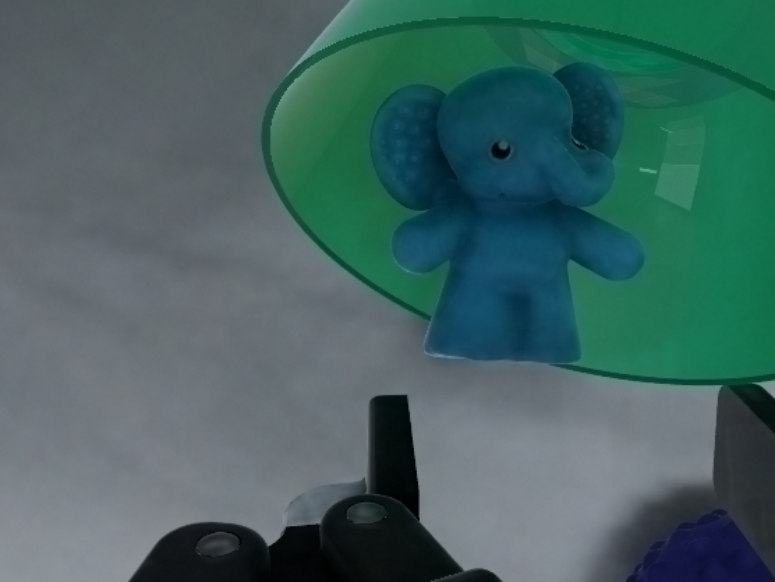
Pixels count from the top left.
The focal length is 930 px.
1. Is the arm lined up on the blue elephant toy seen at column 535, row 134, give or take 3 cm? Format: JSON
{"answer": false}
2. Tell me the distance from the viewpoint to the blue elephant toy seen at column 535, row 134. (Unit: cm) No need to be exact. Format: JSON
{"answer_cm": 26}
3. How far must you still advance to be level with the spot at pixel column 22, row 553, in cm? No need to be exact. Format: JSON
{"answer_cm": 10}
